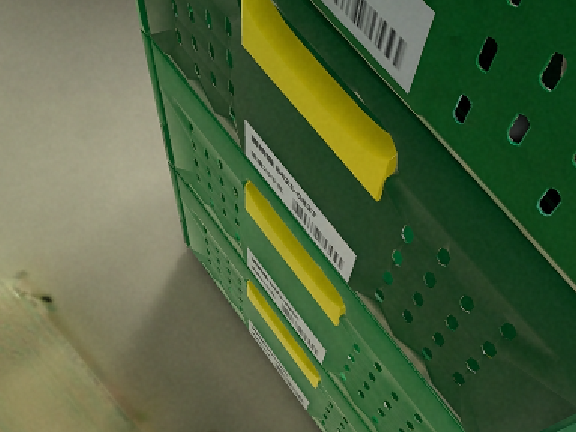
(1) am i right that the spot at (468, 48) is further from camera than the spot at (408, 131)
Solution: No.
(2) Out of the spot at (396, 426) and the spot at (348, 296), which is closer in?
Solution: The spot at (348, 296).
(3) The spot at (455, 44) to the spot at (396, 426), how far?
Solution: 384 mm.
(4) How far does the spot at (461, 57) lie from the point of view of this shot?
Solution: 239 mm.
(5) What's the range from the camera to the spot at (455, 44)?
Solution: 238 mm.
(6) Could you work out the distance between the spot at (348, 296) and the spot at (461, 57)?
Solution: 256 mm.
